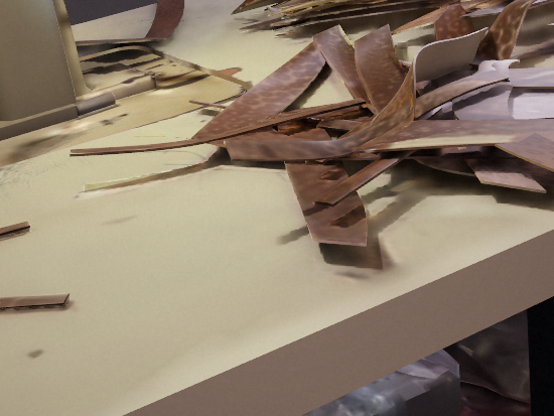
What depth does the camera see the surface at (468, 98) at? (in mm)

Approx. 495 millimeters.

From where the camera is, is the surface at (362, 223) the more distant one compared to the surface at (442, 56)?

No.

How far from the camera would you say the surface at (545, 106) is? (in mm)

Approx. 483 millimeters.

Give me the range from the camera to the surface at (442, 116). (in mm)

Approx. 483 millimeters.

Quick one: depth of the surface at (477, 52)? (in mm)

Approx. 597 millimeters.

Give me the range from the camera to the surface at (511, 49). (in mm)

Approx. 591 millimeters.

